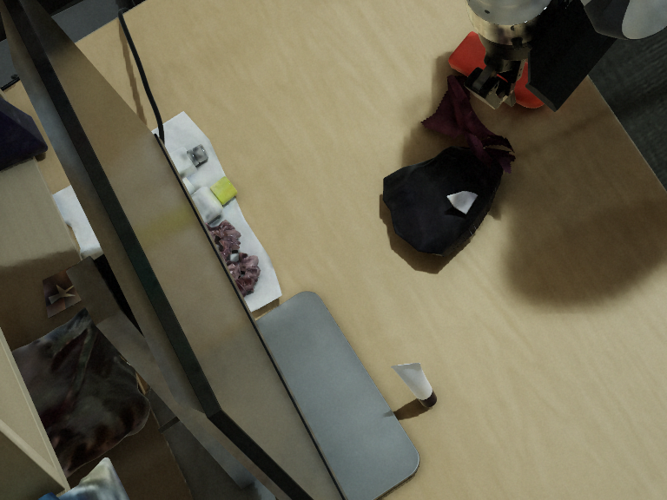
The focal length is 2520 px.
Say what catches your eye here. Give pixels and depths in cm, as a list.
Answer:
- black pouch (459, 198): 251.0 cm
- computer monitor (339, 440): 246.9 cm
- purple cloth (458, 110): 260.4 cm
- white tube (412, 378): 241.3 cm

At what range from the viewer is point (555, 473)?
2.386 m

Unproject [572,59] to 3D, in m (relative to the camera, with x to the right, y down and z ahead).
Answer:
(0.228, -0.181, 2.397)

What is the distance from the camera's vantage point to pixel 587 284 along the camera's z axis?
8.109ft

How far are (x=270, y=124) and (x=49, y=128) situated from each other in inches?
21.16

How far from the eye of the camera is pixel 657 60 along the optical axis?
3.484m

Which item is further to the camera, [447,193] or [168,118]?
[168,118]

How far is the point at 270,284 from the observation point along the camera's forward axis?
258.2 cm

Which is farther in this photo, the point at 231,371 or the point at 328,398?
the point at 328,398

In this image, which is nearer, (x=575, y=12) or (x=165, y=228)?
(x=165, y=228)

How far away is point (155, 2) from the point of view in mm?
2818

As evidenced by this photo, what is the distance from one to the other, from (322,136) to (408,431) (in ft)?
1.207

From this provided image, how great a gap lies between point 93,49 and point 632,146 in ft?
2.122

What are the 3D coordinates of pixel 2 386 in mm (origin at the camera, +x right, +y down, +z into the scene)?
(-268, 111, 2036)

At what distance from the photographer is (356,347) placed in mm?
2522

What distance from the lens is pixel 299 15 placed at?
2.744 m

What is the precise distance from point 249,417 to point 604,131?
26.52 inches

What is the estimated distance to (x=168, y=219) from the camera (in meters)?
2.254
